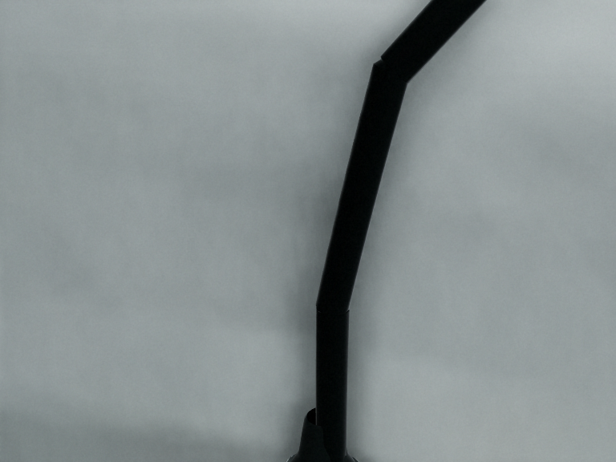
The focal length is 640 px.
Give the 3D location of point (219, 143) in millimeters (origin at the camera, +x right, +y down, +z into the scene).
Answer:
(-12, -12, 85)

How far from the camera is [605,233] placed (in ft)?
0.278

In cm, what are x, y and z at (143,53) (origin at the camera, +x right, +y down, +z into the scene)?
(-2.1, -2.3, 8.2)

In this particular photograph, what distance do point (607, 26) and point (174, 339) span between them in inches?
2.80

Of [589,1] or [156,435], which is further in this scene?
[156,435]

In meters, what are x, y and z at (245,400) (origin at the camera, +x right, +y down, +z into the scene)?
(-0.009, 0.026, 0.096)

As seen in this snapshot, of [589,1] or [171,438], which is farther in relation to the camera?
[171,438]

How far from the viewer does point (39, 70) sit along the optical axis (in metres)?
0.084

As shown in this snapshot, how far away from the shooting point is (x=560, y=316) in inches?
3.49

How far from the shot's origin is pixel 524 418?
0.094m

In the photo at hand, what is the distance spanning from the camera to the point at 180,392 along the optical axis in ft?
0.317

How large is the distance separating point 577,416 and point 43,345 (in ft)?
0.261

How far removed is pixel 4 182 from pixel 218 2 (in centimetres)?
3.9

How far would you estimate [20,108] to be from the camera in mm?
85

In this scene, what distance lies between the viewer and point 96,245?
0.090 meters

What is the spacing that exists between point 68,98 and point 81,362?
3.9 cm

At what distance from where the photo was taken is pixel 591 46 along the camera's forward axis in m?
0.078

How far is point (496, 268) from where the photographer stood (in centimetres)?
8.7

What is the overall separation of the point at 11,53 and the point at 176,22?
0.022 meters

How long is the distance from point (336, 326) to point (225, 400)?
25mm
